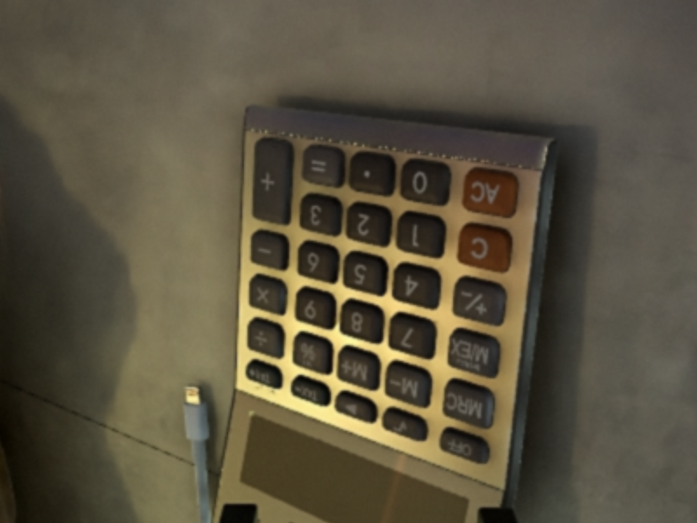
Which one is closer up, point (286, 251) or the white cable adapter near (199, 426)? Reply in plain English.
It's point (286, 251).

How much further away from here is point (169, 2) than point (399, 9)? Reply in plain English.
My estimate is 5.3 centimeters.

Which one is farther, camera-wise: point (14, 365) or point (408, 445)? Reply in plain English.
My answer is point (14, 365).

Give the 3D distance separating point (408, 445) and the white cable adapter near (199, 426). Reply in plain English.
approx 9.9 centimeters

Which of these is closer to the viewer: point (469, 468) or point (68, 511)? Reply in plain English.
That's point (469, 468).

Give me the direct distance from point (169, 2) to point (286, 251). Reply in plain English.
Best guess: 9.6 centimeters.

